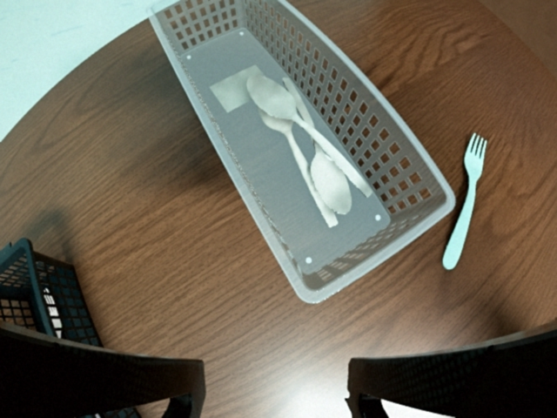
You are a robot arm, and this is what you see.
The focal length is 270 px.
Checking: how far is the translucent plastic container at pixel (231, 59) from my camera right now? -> Approx. 30.0 centimetres
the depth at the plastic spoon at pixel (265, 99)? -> Approx. 26.1 centimetres
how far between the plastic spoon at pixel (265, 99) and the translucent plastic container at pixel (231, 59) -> Approx. 9.5 centimetres
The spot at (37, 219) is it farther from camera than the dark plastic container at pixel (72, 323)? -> Yes
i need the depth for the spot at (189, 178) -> Approx. 26.4 centimetres
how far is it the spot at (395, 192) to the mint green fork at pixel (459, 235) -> Approx. 8.2 centimetres
